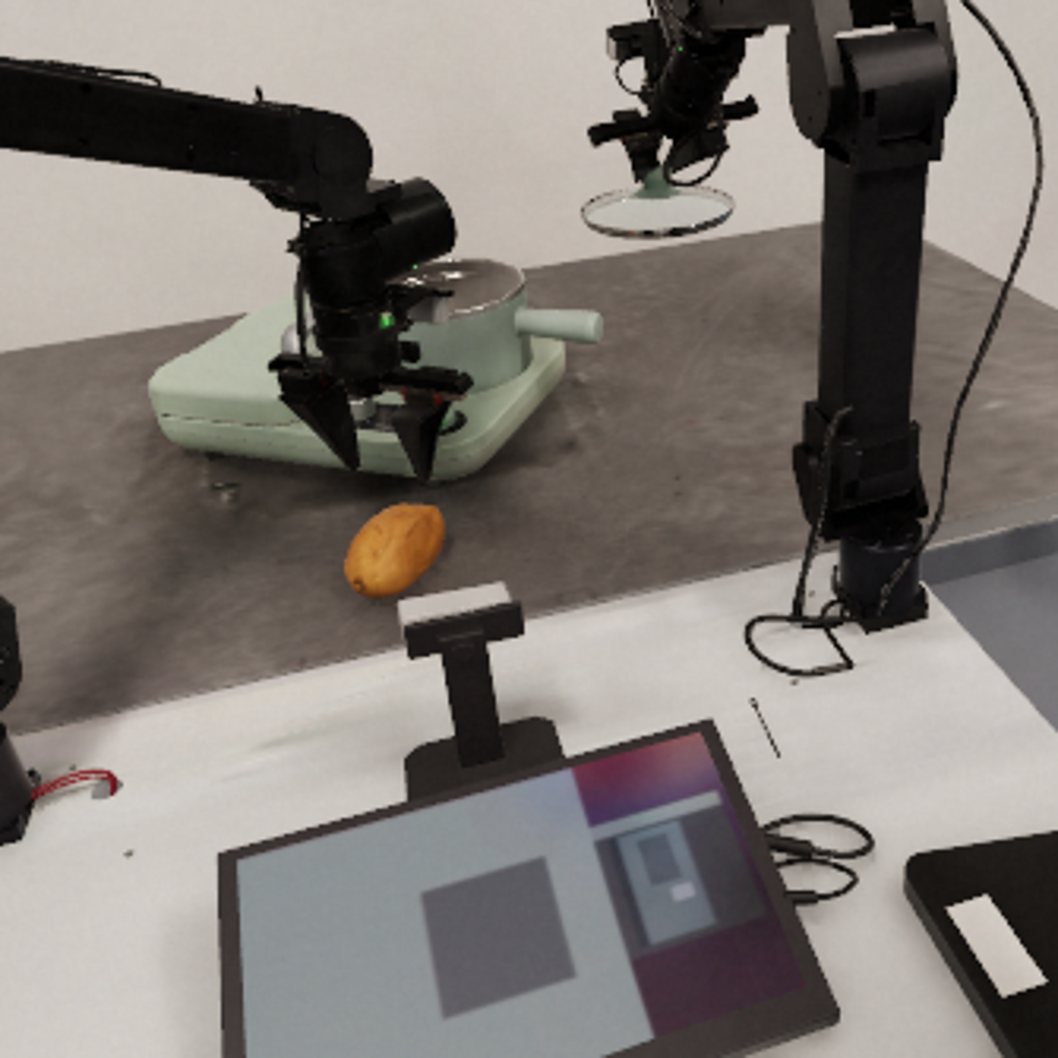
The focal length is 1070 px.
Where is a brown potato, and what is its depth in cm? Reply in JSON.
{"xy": [367, 566], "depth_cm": 83.2}
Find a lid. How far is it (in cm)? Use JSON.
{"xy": [611, 213], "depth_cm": 104.8}
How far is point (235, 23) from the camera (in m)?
1.278
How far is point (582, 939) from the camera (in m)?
0.524
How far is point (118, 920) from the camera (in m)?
0.593
